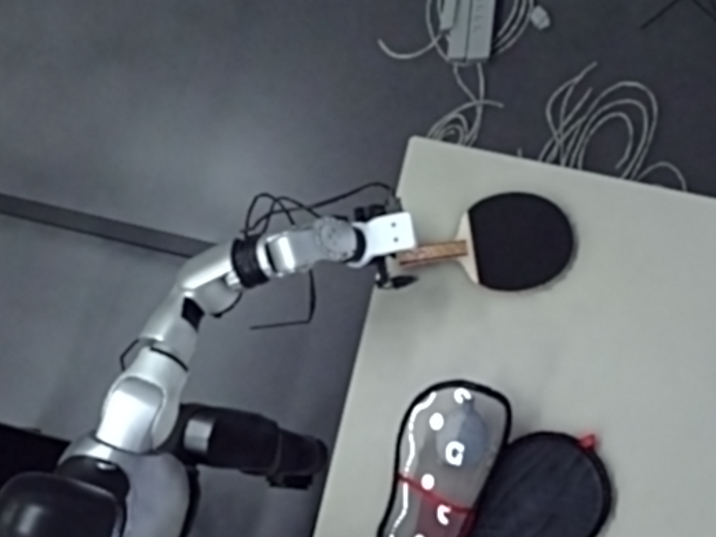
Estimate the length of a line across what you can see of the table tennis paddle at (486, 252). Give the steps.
Real span ~ 13.4 cm
Opposite edges: (486, 197), (486, 288)
Apparent span = 288 - 197 = 91 px
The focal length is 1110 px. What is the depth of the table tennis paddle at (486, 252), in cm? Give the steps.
Distance = focal length * real span / apparent span = 1110 * 13.4 / 91 = 163.5 cm
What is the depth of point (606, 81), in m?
2.437
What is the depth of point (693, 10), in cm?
245.2
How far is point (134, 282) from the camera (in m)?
2.439
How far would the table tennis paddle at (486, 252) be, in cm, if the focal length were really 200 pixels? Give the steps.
Distance = focal length * real span / apparent span = 200 * 13.4 / 91 = 29.5 cm
